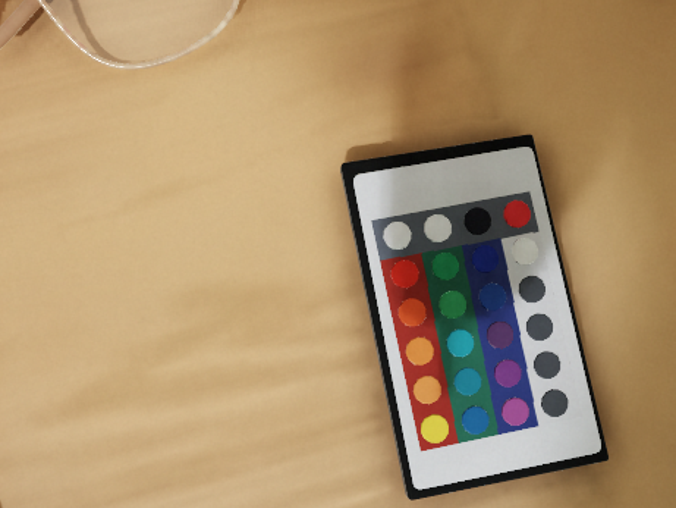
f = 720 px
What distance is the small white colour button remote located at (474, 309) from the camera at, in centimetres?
19.3 centimetres
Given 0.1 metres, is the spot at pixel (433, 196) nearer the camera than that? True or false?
false
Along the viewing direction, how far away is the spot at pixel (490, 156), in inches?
7.8 inches
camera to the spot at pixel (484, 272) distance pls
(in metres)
0.194 metres
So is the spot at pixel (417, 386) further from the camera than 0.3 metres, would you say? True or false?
false
